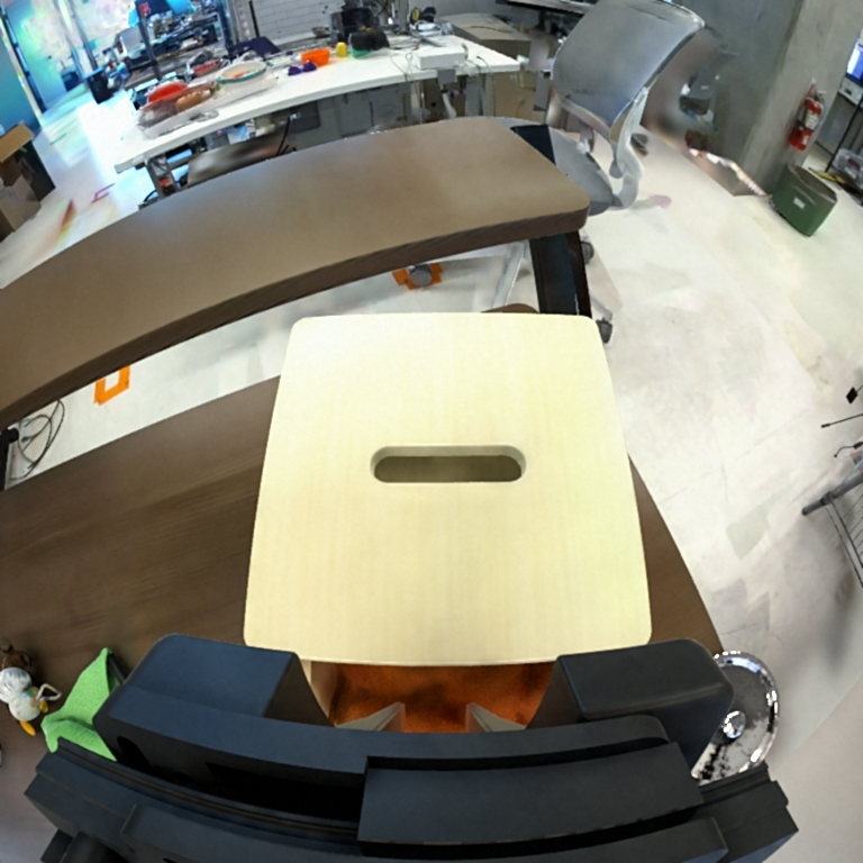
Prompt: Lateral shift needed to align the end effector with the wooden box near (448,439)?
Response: 0.4 cm to the right

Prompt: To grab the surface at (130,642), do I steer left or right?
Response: left

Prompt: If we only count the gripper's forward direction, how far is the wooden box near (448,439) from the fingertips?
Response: 6.0 cm

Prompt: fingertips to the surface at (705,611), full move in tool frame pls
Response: 17.6 cm to the right, 4.3 cm down and 9.5 cm forward

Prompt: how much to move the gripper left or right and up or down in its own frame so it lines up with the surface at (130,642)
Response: 20.6 cm to the left and 6.6 cm down

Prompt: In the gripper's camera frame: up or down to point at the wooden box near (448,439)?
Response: up

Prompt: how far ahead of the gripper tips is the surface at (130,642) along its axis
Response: 7.5 cm

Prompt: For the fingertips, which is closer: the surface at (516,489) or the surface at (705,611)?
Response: the surface at (516,489)

